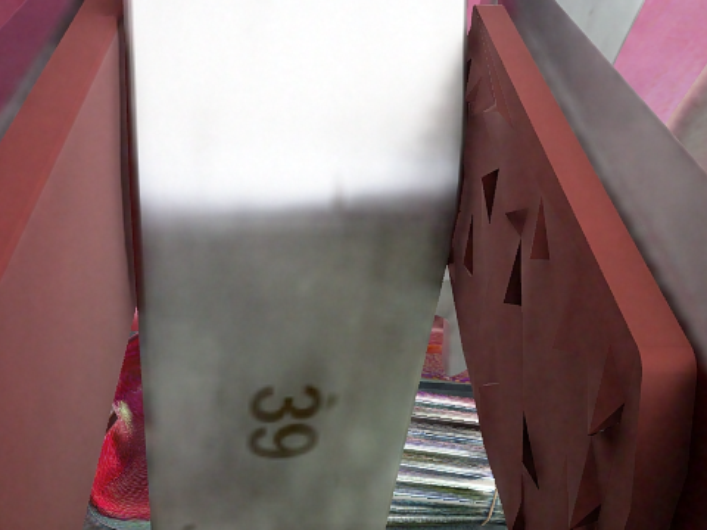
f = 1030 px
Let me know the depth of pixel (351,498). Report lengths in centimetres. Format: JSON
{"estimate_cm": 9}
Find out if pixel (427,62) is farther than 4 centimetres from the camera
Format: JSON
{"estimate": true}
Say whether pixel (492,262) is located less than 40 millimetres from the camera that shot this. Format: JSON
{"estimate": false}
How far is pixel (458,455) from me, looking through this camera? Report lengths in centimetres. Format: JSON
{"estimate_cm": 40}
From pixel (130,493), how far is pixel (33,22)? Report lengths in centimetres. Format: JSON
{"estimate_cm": 30}
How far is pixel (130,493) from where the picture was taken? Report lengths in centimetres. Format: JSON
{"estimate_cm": 35}
